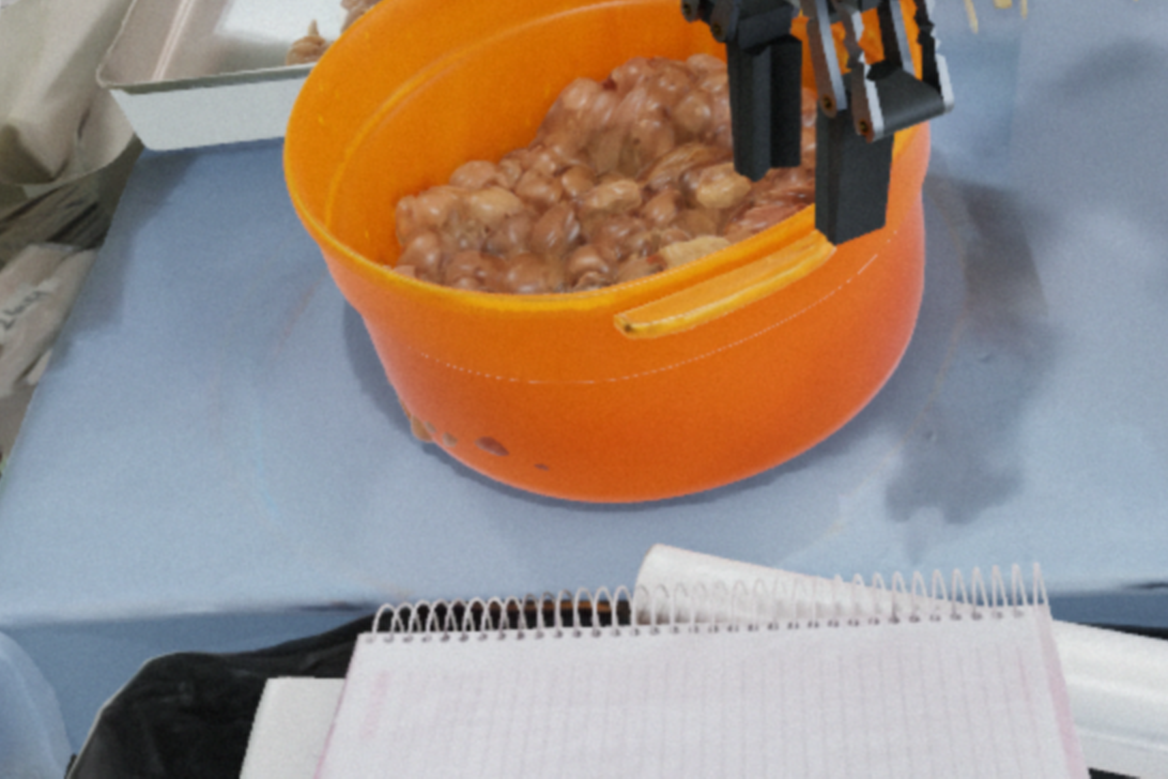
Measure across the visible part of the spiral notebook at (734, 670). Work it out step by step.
Actual span ~ 26.9 cm
Edge pixels: (349, 670), (1063, 670)
Span in pixels = 1063 - 349 = 714 px
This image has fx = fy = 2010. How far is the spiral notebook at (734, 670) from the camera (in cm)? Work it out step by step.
Distance from the camera = focal length * actual span / span in pixels = 2010 * 26.9 / 714 = 75.7 cm
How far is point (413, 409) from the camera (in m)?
0.948
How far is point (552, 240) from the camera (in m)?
1.016
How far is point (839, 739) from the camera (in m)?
0.711
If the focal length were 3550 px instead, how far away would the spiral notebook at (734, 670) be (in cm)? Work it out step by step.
Distance from the camera = focal length * actual span / span in pixels = 3550 * 26.9 / 714 = 133.7 cm
